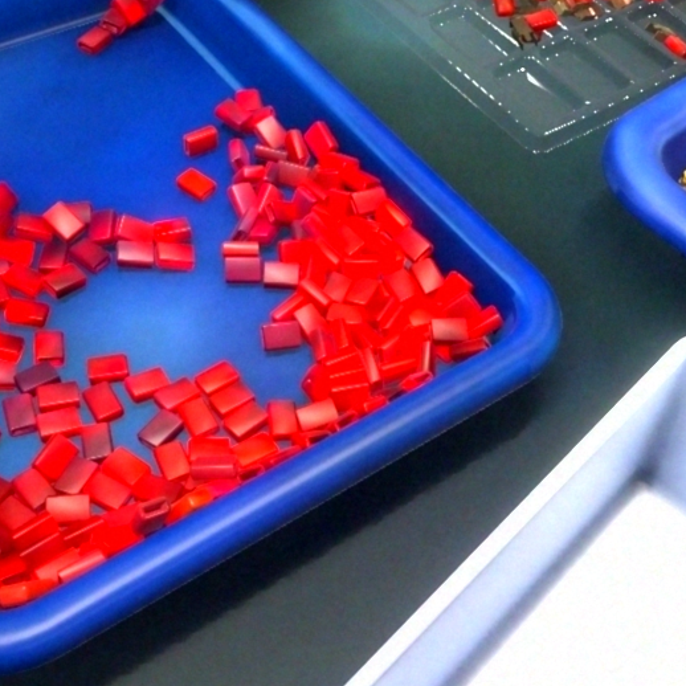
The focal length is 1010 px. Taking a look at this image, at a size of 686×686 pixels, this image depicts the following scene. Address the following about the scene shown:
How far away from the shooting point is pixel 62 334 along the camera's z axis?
288mm

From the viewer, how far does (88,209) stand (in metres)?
0.32

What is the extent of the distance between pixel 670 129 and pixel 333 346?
0.14 meters

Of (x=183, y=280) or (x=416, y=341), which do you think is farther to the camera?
(x=183, y=280)

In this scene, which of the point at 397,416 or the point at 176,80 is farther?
the point at 176,80

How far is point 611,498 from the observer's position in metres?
0.28

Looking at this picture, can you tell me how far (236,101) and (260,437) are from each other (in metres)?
0.14

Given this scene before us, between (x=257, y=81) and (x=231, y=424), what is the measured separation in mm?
146

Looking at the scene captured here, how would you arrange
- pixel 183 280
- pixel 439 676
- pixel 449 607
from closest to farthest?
1. pixel 449 607
2. pixel 439 676
3. pixel 183 280

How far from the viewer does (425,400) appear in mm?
261

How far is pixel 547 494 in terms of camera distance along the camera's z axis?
0.21m

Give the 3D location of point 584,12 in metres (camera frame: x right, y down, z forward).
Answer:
(0.101, -0.138, 0.423)

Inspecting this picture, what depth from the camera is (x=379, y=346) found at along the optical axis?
288 millimetres

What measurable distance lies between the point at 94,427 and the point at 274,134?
126 millimetres

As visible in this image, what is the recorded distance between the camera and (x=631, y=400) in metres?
0.23

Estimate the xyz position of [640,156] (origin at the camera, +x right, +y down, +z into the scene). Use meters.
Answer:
(0.095, -0.059, 0.321)

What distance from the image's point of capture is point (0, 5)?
367 millimetres
